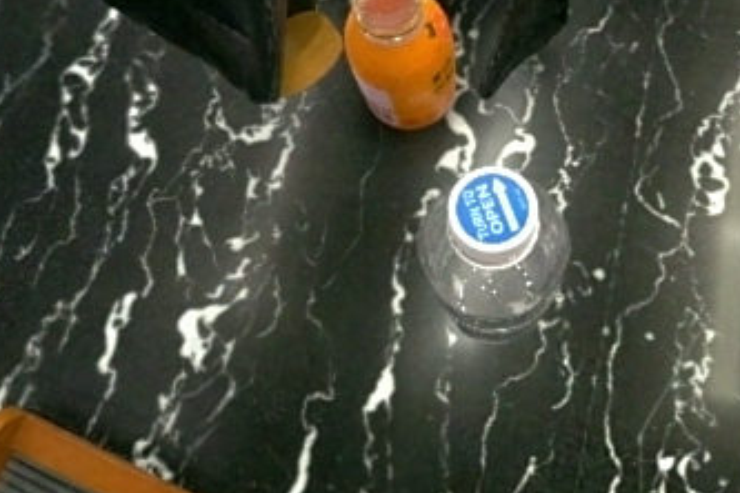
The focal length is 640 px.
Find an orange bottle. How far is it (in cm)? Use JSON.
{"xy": [392, 25], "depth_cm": 34.6}
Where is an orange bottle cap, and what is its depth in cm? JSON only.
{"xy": [316, 54], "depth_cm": 26.2}
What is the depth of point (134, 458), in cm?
39.4
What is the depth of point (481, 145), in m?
0.442
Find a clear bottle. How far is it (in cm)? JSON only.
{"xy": [470, 303], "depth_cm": 24.3}
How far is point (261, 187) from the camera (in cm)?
44.0
